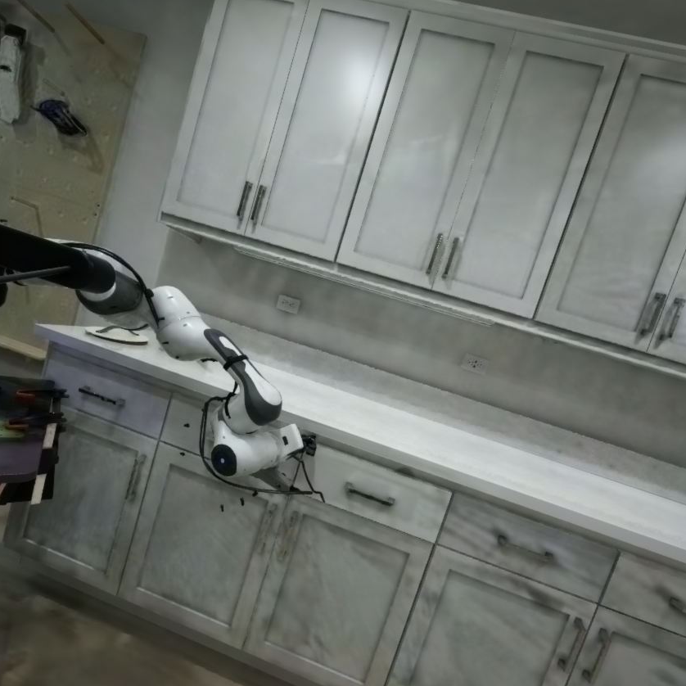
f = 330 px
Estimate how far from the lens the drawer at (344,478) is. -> 0.98 metres
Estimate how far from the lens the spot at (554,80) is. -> 1.21 metres
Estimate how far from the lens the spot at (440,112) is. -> 1.27 metres
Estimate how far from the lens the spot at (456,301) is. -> 1.27 metres
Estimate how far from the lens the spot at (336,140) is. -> 1.33 metres
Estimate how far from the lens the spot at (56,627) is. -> 1.08 metres
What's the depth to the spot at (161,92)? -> 1.79 metres
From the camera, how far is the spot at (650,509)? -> 1.13 metres
